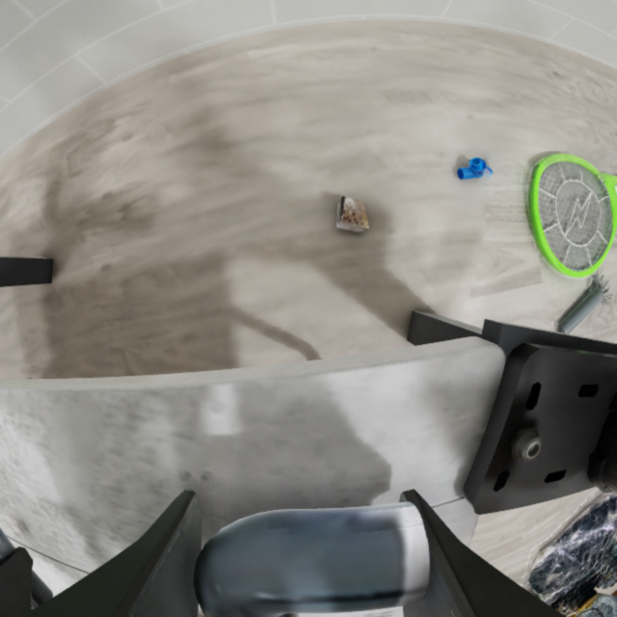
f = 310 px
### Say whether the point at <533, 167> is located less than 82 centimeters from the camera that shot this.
yes

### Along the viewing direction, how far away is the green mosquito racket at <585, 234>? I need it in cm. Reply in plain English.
Estimated at 38.3 centimeters.

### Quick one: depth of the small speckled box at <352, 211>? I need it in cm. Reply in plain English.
About 35.2 centimeters from the camera.

